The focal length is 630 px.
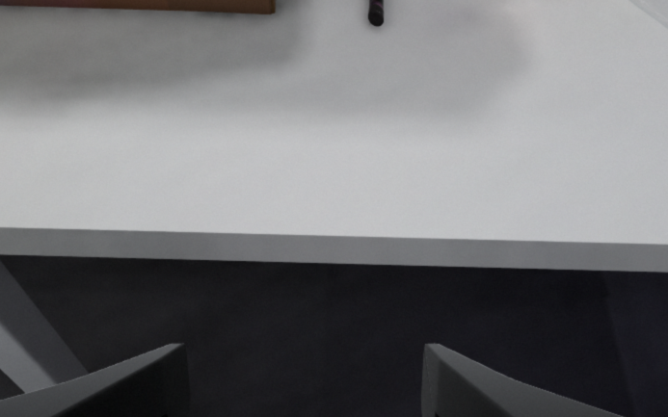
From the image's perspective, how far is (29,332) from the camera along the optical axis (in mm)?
584

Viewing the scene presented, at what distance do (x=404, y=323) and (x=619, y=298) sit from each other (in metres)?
0.395

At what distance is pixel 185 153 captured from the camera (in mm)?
336

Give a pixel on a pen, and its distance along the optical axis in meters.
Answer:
(374, 20), 0.401 meters

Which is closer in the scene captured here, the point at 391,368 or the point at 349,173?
the point at 349,173

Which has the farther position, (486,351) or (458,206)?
(486,351)

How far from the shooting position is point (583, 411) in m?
0.069

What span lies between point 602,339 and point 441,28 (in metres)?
0.855

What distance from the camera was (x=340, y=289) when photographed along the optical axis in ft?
3.745

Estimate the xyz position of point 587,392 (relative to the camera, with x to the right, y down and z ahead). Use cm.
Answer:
(41.5, 30.2, 102.1)

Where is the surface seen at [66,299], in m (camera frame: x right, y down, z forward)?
(-0.484, 0.166, 1.129)

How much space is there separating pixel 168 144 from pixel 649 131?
10.41 inches

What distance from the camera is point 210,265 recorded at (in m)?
1.174

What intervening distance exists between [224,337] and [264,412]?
0.154m

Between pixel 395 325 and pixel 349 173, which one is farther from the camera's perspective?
pixel 395 325

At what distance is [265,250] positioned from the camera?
316mm

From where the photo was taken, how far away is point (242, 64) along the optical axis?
0.382 metres

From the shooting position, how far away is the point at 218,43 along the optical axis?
1.292ft
